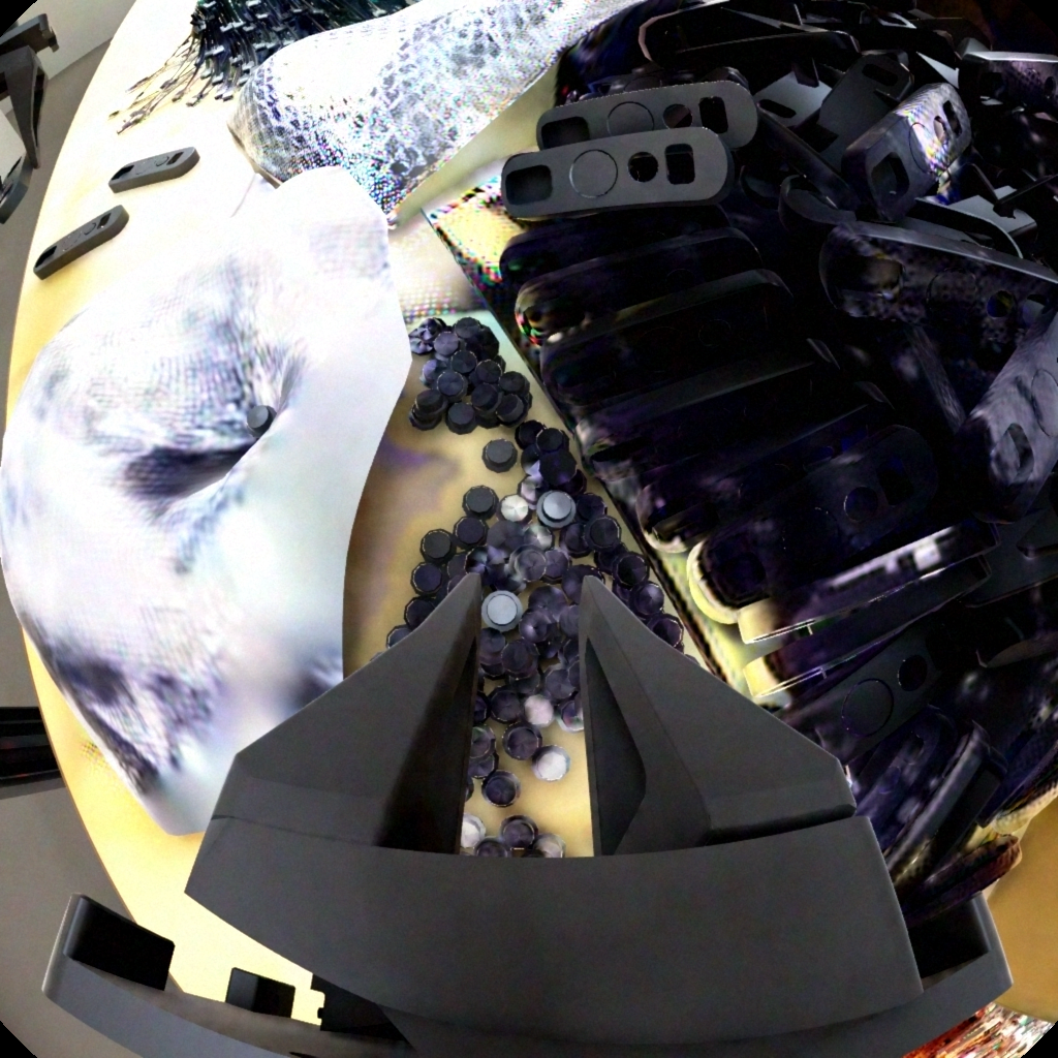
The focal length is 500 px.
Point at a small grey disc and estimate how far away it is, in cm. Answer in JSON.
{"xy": [493, 609], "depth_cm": 15.3}
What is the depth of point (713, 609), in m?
0.150
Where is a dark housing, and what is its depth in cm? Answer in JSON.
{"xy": [612, 187], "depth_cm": 14.5}
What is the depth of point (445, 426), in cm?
18.0
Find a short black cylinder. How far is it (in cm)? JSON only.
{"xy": [511, 404], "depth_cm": 17.0}
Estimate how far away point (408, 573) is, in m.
0.165
